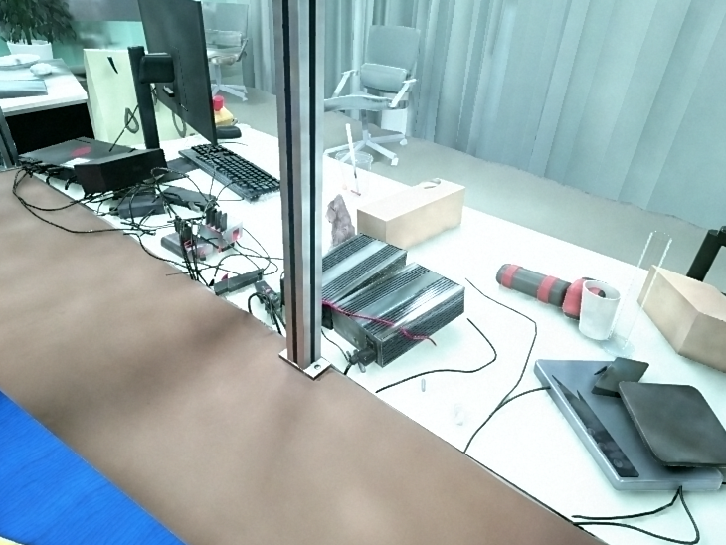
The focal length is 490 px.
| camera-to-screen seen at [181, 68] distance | 126.4 cm |
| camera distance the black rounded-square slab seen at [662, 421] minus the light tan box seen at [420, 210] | -42.0 cm |
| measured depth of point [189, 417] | 68.1 cm |
